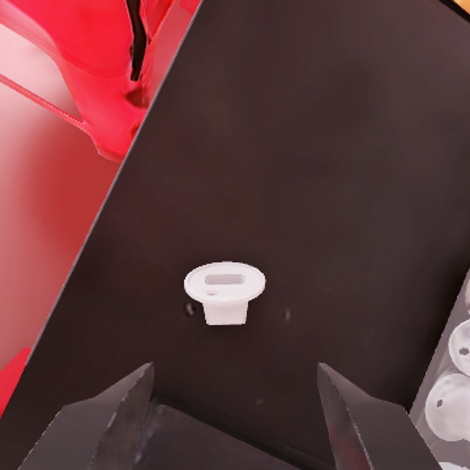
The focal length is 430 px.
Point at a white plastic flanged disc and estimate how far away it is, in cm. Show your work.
Position in the image: (217, 280)
Edges: (187, 293), (260, 293)
Span in the image = 260 - 187 = 73 px
Physical span: about 2.9 cm
Depth = focal length * physical span / span in the image = 430 * 2.9 / 73 = 17.1 cm
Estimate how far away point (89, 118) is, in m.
0.626
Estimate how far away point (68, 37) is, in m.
0.428
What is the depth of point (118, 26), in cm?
44.0
